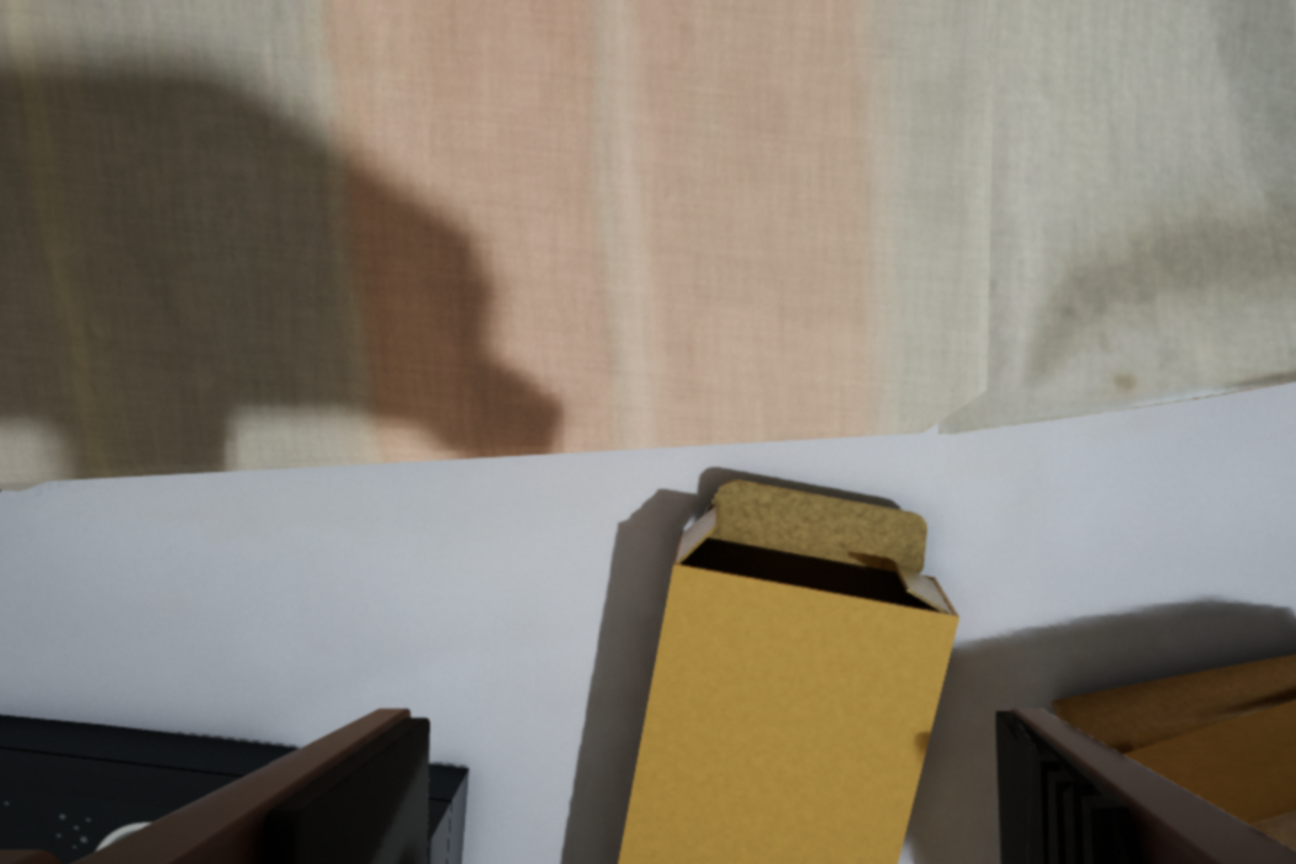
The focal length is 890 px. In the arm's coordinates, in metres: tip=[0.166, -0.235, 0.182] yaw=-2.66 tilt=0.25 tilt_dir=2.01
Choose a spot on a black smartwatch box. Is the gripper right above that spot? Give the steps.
Black smartwatch box: pixel (239, 752)
Where the gripper would land: (730, 451)
Offset right in the picture ≈ -0.194 m
Offset up in the picture ≈ -0.121 m
Picture right, in the arm's axes = (cos(yaw), sin(yaw)) = (cos(-2.66), sin(-2.66)) = (-0.886, -0.463)
Picture up, in the arm's axes = (-sin(yaw), cos(yaw)) = (0.463, -0.886)
Move = offset right × picture right + offset up × picture up = -0.194 × (-0.886, -0.463) + (-0.121) × (0.463, -0.886) = (0.116, 0.197) m
Goal = tip + move = (0.166, -0.235) + (0.116, 0.197) = (0.282, -0.038) m
Length of the move = √(0.116² + 0.197²) = 0.229 m
Lined up (within 0.02 m)? 0.229 ≥ 0.02, so no
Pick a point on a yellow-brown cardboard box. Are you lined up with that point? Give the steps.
Yellow-brown cardboard box: pixel (747, 764)
Where the gripper would land: (730, 451)
Offset right in the picture ≈ 0.006 m
Offset up in the picture ≈ -0.106 m
Picture right, in the arm's axes = (cos(yaw), sin(yaw)) = (cos(-2.66), sin(-2.66)) = (-0.886, -0.463)
Picture up, in the arm's axes = (-sin(yaw), cos(yaw)) = (0.463, -0.886)
Move = offset right × picture right + offset up × picture up = 0.006 × (-0.886, -0.463) + (-0.106) × (0.463, -0.886) = (-0.054, 0.091) m
Goal = tip + move = (0.166, -0.235) + (-0.054, 0.091) = (0.112, -0.144) m
Length of the move = √((-0.054)² + 0.091²) = 0.106 m
Lined up (within 0.02 m)? 0.106 ≥ 0.02, so no
